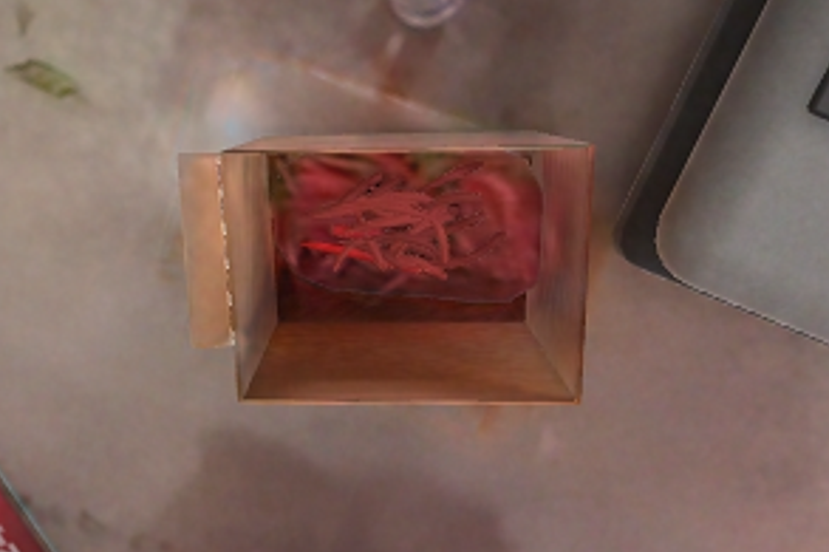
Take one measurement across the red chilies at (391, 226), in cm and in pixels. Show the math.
Actual size ≈ 22.5 cm
Edges: (275, 226), (540, 226)
Apparent size = 540 - 275 = 265 px
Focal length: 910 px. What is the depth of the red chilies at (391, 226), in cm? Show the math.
Distance = focal length * actual size / apparent size = 910 * 22.5 / 265 = 77.3 cm
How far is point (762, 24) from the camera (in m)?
0.644
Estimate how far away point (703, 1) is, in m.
0.783
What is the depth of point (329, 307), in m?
0.867
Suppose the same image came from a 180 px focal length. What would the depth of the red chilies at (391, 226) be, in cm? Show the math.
Distance = focal length * actual size / apparent size = 180 * 22.5 / 265 = 15.3 cm
